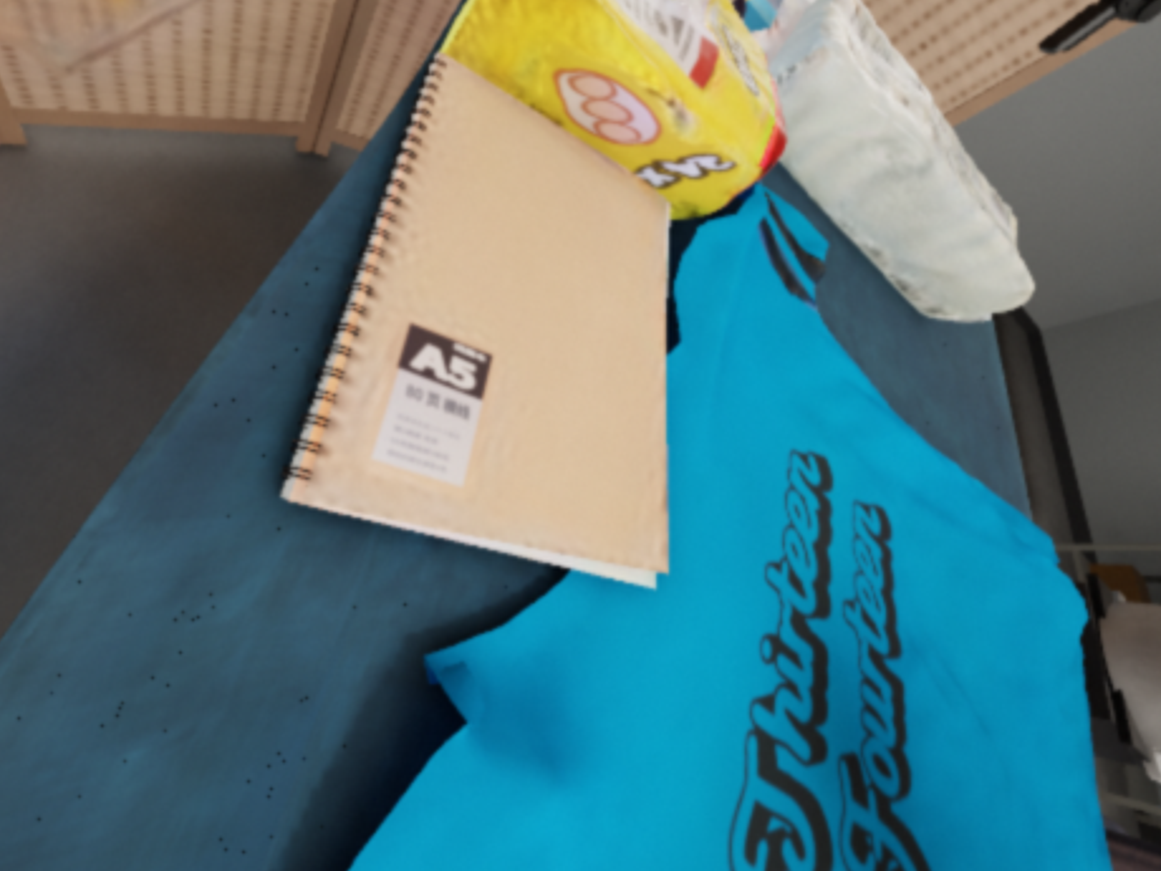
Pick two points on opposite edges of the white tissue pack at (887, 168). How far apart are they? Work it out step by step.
Physical size: about 32.7 cm
Edge pixels: (774, 20), (996, 312)
Size in pixels = sqrt((996 - 774)^2 + (312 - 20)^2) = 367 px
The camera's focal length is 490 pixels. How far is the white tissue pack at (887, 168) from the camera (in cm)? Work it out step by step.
Distance = focal length * physical size / size in pixels = 490 * 32.7 / 367 = 43.7 cm
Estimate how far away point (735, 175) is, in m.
0.260
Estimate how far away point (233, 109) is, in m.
0.908
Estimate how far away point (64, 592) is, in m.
0.125
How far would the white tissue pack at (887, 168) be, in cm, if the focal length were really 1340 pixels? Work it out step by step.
Distance = focal length * physical size / size in pixels = 1340 * 32.7 / 367 = 119.4 cm
